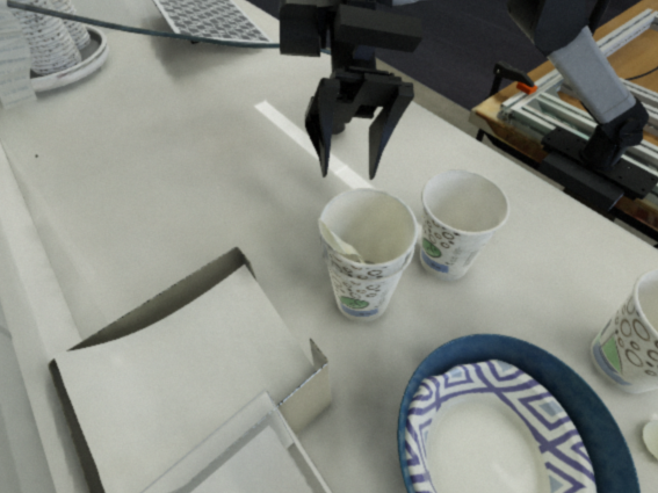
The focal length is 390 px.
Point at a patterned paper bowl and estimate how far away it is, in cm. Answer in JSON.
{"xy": [508, 430], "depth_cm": 35.4}
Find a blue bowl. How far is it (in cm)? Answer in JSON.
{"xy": [611, 462], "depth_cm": 30.4}
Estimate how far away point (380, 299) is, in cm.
38.4
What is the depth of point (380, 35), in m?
0.405
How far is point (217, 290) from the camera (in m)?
0.356
